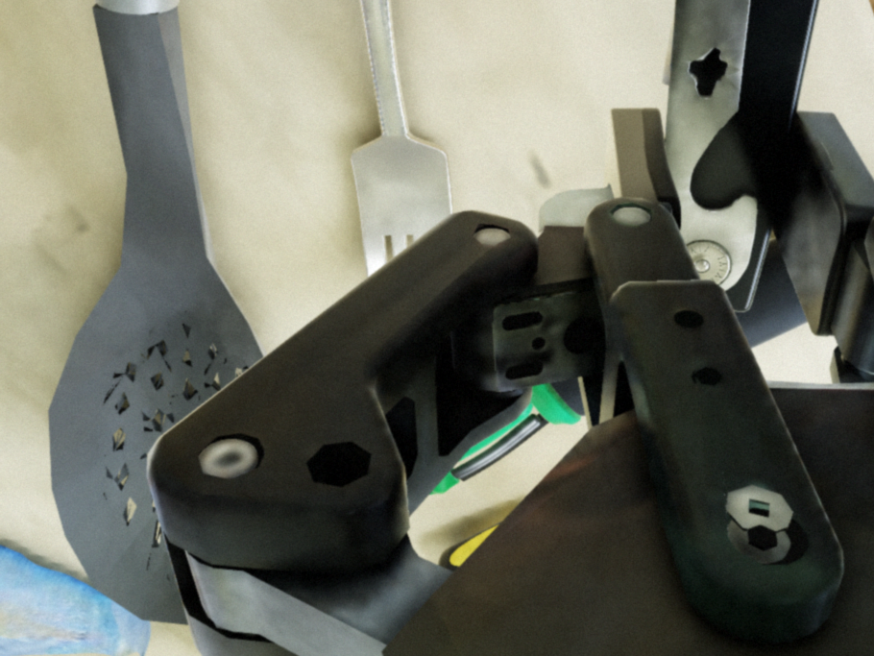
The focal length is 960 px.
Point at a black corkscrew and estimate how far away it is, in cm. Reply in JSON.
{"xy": [756, 69], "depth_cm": 15.0}
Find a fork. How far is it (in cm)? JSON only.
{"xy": [420, 184], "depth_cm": 24.9}
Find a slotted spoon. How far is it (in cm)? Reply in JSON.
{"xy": [176, 272], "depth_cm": 26.0}
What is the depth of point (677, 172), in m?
0.161
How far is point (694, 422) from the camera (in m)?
0.085
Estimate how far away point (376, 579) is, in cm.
8.7
